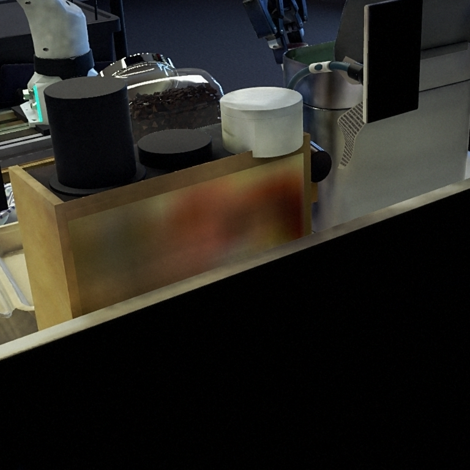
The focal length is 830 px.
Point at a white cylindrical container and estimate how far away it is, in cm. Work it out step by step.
Pixel: (264, 126)
Endpoints: (221, 122), (302, 122)
Span in the image = 302 − 221 = 81 px
Actual span ≈ 7.5 cm
Distance from the camera = focal length × actual span ÷ span in the image = 830 × 7.5 ÷ 81 = 76.9 cm
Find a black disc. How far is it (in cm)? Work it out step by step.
Pixel: (175, 141)
Endpoints: (137, 149), (212, 149)
Span in the image = 212 − 137 = 75 px
Actual span ≈ 6.7 cm
Distance from the camera = focal length × actual span ÷ span in the image = 830 × 6.7 ÷ 75 = 74.1 cm
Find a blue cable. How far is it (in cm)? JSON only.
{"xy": [351, 67], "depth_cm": 81.6}
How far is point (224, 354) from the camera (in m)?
0.773
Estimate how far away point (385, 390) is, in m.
1.053
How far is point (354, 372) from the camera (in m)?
1.006
